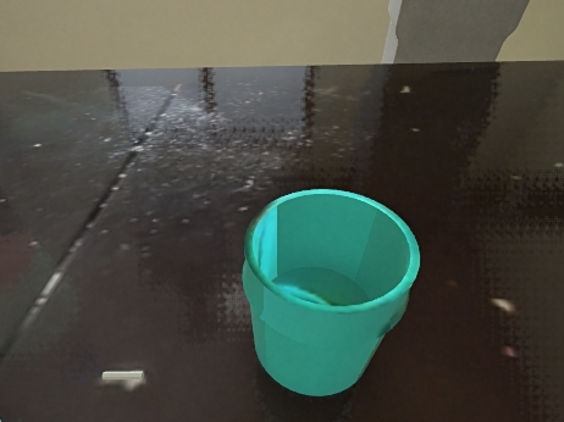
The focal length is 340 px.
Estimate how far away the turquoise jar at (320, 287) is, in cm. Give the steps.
True size ≈ 5.0 cm
Edge pixels: (288, 388), (351, 192)
Apparent size = √((351 − 288)² + (388 − 192)²) = 206 px
Depth = focal length × true size ÷ apparent size = 340 × 5.0 ÷ 206 = 8.3 cm
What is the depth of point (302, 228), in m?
0.084
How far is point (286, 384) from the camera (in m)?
0.086
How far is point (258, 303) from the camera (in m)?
0.068
